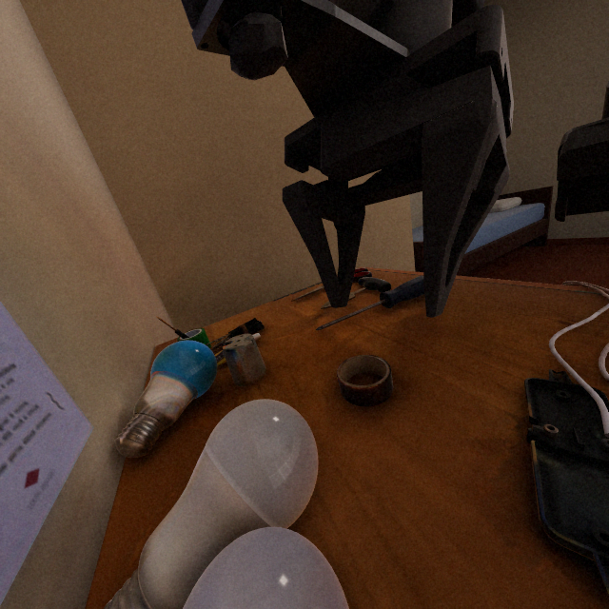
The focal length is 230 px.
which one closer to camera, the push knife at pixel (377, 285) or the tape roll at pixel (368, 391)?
the tape roll
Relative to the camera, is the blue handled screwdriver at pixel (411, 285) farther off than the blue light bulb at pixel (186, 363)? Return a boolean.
true
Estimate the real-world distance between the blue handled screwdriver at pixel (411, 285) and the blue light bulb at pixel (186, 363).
approx. 286 mm
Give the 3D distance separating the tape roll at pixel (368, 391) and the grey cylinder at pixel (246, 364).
approx. 118 mm
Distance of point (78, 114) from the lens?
approx. 506 mm
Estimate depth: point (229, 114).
approx. 634 mm
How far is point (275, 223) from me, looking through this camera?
approx. 751 mm
